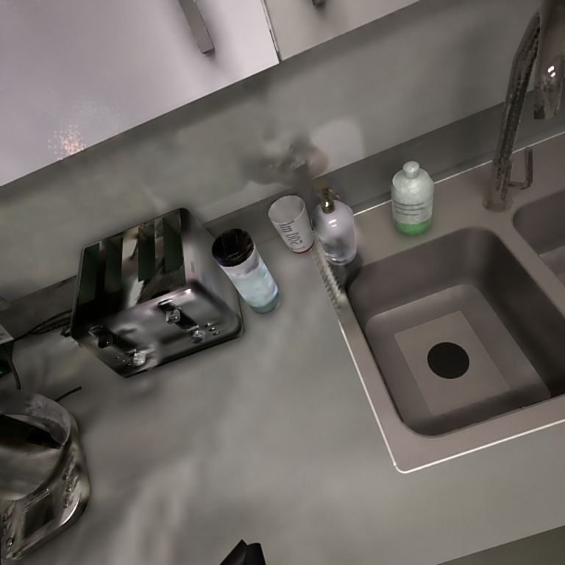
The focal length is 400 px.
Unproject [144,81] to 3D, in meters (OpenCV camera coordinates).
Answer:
(-0.098, -0.143, 0.282)

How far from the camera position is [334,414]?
0.634 meters

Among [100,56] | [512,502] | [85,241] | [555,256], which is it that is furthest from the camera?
[555,256]

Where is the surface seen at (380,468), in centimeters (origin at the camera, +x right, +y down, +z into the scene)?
(14.2, 26.9, 57.3)

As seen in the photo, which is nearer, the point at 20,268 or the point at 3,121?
the point at 3,121

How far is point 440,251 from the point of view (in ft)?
2.604

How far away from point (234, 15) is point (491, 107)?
699mm

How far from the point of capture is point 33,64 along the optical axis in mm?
259

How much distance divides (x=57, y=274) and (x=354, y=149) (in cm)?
67.4

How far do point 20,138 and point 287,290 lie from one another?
557mm

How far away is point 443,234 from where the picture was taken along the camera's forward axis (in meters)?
0.762

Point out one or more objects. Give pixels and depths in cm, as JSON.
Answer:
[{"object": "soap dispenser", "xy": [343, 251], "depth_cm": 75.0}, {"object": "white cup", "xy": [286, 221], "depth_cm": 83.2}, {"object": "steel toaster", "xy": [134, 311], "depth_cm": 63.9}, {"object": "pale travel mug", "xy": [253, 268], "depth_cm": 67.0}]

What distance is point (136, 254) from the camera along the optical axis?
711 mm

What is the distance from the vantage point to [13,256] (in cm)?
78.4

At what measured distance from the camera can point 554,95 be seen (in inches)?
16.24

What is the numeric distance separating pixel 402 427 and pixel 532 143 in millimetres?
653

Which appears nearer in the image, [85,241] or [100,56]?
[100,56]

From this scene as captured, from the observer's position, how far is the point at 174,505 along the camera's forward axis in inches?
24.66
